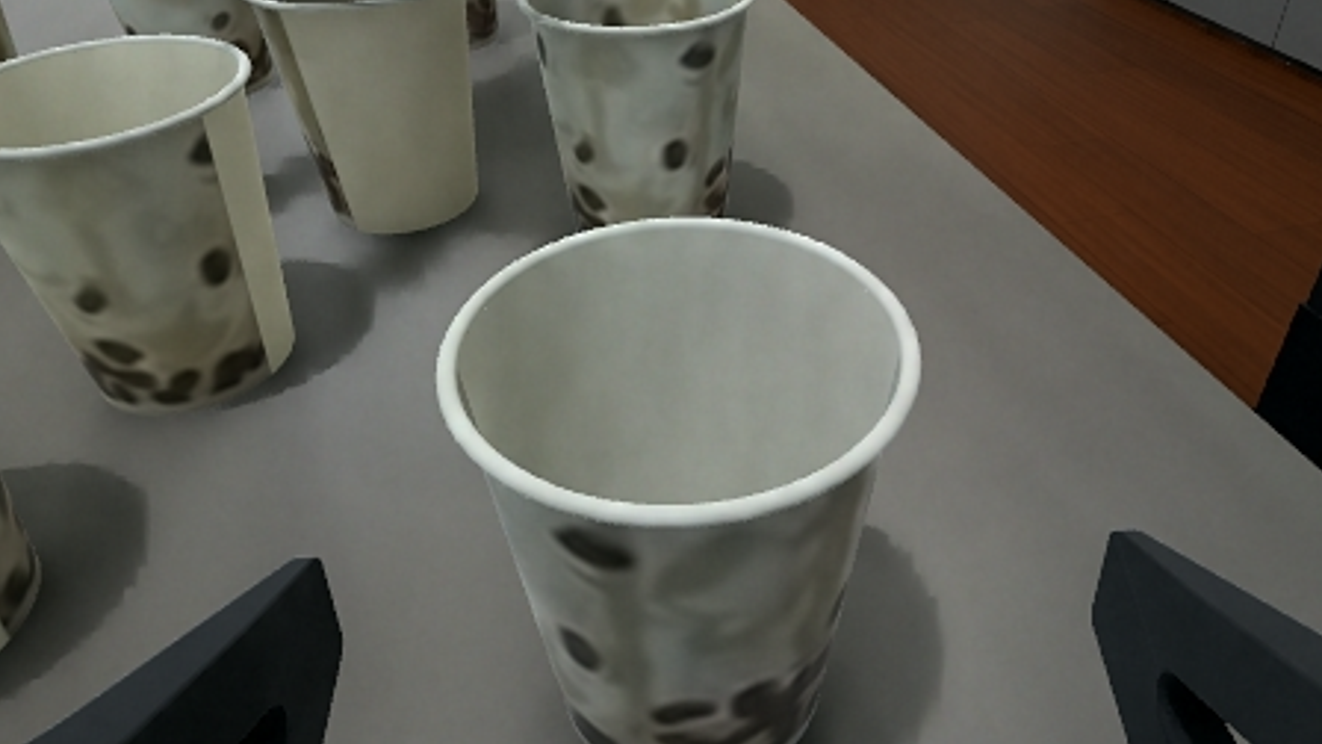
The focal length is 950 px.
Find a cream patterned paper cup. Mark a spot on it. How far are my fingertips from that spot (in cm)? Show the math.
Where the fingertips would meet: at (719, 585), depth: about 10.7 cm
Cream patterned paper cup: at (119, 181), depth: about 23.0 cm
Forward = object depth - fingertip depth = 23.0 - 10.7 = 12.3 cm
Right of the fingertips: about -14.4 cm
Down from the fingertips: about -6.0 cm
Total distance = sqrt(forward^2 + right^2 + down^2) = sqrt(12.3^2 + (-14.4)^2 + (-6.0)^2) = 19.9 cm
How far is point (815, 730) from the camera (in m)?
0.195
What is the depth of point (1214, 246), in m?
1.711
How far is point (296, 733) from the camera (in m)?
0.095
